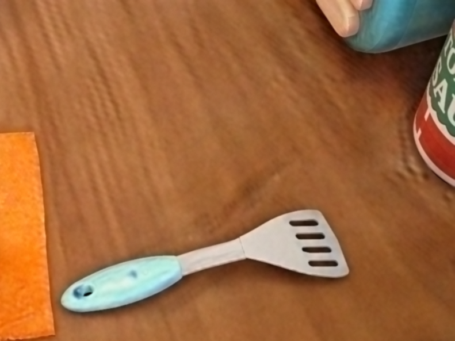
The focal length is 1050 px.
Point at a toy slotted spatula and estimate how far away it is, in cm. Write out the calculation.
Pixel: (141, 272)
Opposite edges: (89, 275), (338, 241)
Size in the image = √((338 − 89)² + (275 − 241)²) = 251 px
Physical size ≈ 11.4 cm
Depth = focal length × physical size ÷ size in the image = 1050 × 11.4 ÷ 251 = 47.7 cm
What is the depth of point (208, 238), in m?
0.476
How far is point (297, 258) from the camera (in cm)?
46.3
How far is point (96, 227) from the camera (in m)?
0.477
